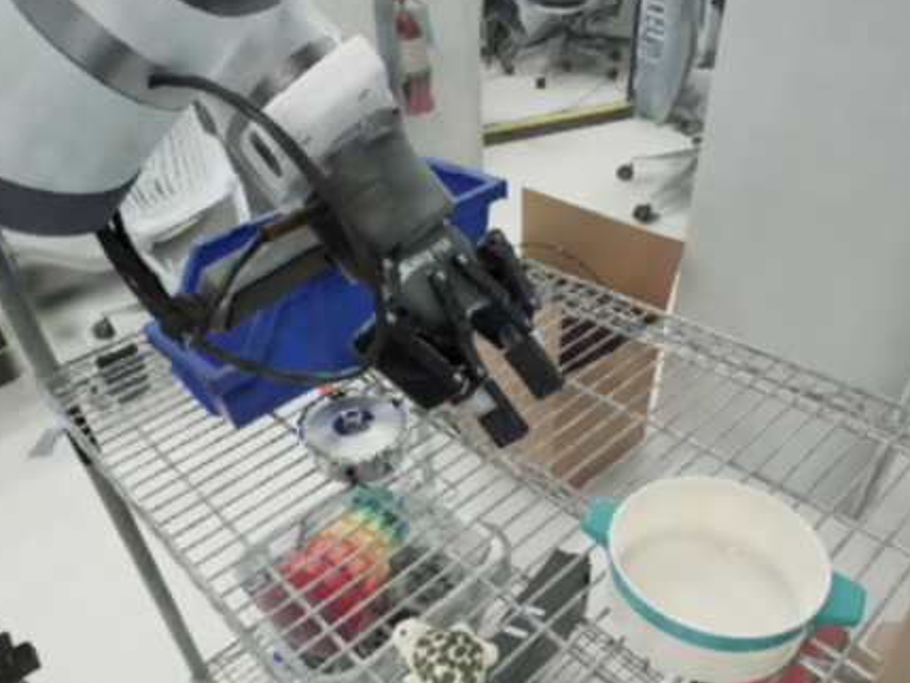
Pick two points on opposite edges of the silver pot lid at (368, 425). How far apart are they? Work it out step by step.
Actual size ≈ 9.8 cm
Opposite edges: (297, 425), (411, 425)
Size in the image = 411 − 297 = 114 px
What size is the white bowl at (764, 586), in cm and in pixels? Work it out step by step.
Actual size ≈ 13.4 cm
Opposite edges: (608, 612), (820, 541)
Size in the image = √((820 − 608)² + (612 − 541)²) = 224 px
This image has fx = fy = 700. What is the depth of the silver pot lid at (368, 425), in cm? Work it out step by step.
Depth = focal length × actual size / size in the image = 700 × 9.8 / 114 = 60.2 cm
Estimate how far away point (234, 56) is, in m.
0.334
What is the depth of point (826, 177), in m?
1.144
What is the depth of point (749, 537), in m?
0.481
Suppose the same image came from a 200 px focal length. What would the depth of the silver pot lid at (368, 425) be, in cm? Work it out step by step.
Depth = focal length × actual size / size in the image = 200 × 9.8 / 114 = 17.2 cm
